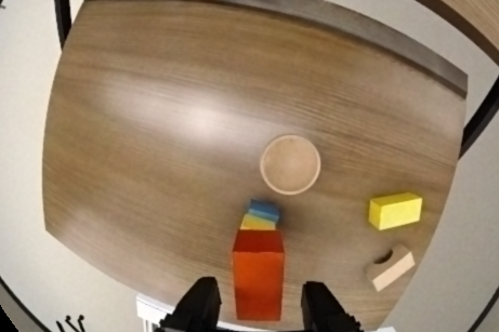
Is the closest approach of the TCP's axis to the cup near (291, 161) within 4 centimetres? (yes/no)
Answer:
no
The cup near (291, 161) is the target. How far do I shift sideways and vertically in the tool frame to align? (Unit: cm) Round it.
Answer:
right: 3 centimetres / up: 7 centimetres
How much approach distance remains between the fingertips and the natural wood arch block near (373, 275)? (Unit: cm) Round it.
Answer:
approx. 9 centimetres
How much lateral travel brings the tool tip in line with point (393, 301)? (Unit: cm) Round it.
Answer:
right: 21 centimetres
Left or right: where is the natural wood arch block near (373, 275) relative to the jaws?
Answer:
right
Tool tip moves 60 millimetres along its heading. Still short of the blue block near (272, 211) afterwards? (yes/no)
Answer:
yes
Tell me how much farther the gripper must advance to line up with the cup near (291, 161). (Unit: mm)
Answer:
approx. 89 millimetres
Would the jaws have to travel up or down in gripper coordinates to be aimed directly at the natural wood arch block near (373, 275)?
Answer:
down
